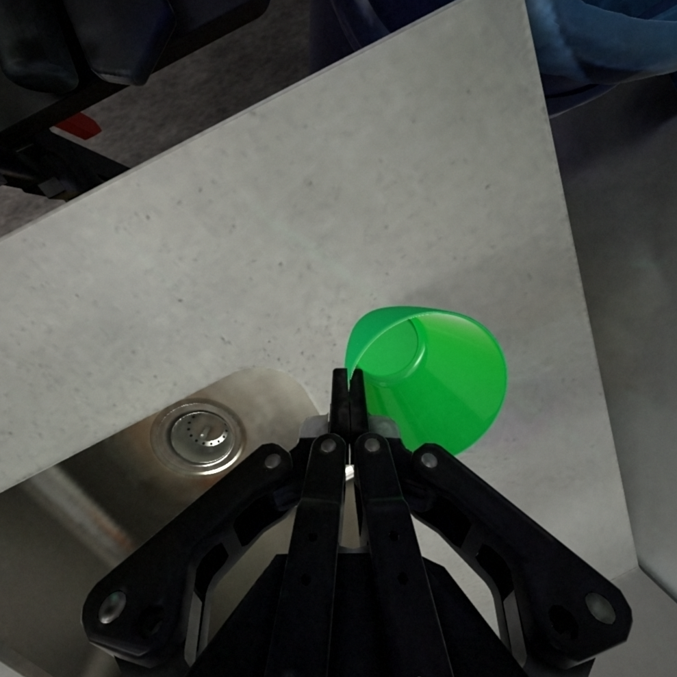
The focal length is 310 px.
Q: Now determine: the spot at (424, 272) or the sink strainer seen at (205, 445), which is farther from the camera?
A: sink strainer seen at (205, 445)
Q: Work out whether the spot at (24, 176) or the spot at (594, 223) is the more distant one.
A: spot at (594, 223)
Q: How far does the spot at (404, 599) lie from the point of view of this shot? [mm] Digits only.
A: 69
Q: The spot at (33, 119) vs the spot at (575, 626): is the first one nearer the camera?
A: No.
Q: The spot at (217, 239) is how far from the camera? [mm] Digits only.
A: 216
